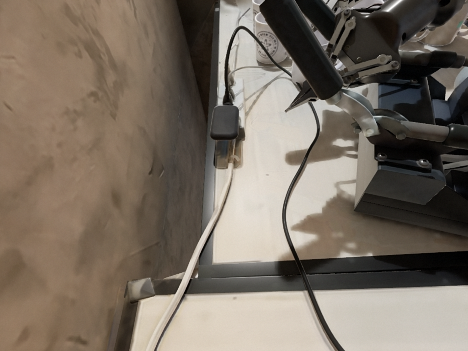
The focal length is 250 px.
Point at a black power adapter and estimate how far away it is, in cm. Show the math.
Pixel: (224, 126)
Endpoints: (211, 120), (238, 121)
Size in pixels = sqrt((238 - 211)^2 + (121 - 120)^2) = 27 px
Real size ≈ 5.0 cm
Depth = focal length * real size / size in pixels = 250 * 5.0 / 27 = 46.3 cm
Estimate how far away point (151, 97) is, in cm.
57.0
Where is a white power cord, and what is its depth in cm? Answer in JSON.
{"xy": [217, 209], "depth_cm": 39.1}
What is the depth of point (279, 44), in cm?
60.1
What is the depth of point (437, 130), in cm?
26.2
